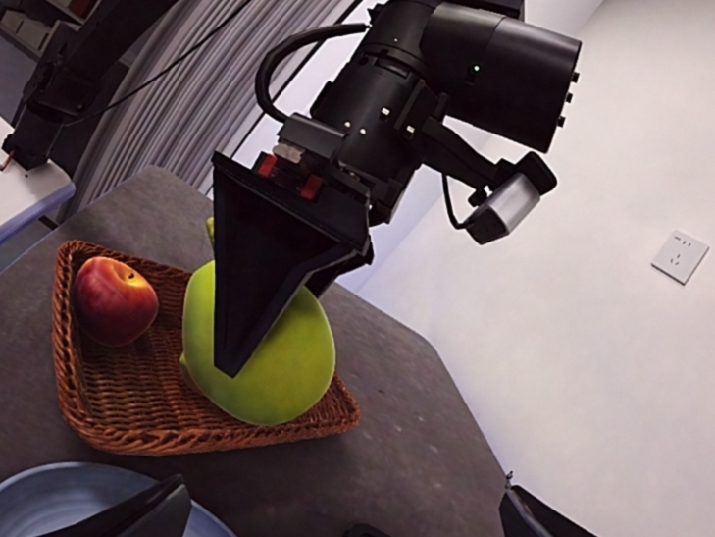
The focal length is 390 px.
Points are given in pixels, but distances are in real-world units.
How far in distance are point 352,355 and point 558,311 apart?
43.3cm

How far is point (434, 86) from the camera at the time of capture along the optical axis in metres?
0.172

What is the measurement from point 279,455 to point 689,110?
1.048m

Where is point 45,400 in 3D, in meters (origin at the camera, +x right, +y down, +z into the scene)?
(-0.228, 0.100, 0.211)

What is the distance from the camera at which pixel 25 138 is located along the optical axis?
0.336m

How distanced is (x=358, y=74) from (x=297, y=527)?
13.26 inches

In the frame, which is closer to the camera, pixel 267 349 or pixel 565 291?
pixel 267 349

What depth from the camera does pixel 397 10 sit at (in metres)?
0.167

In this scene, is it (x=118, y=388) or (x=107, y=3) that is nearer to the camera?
(x=118, y=388)

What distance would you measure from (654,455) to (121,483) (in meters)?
0.646

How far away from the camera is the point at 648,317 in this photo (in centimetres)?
54.4

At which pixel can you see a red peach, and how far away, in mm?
(103, 295), 244 mm

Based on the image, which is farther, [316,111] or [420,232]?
[420,232]

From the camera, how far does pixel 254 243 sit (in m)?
0.148

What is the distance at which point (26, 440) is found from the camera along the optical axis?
17.6 cm

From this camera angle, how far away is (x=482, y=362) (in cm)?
82.7

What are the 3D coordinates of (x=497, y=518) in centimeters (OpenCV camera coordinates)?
(20.3, 37.2, 46.9)

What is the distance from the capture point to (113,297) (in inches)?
9.74
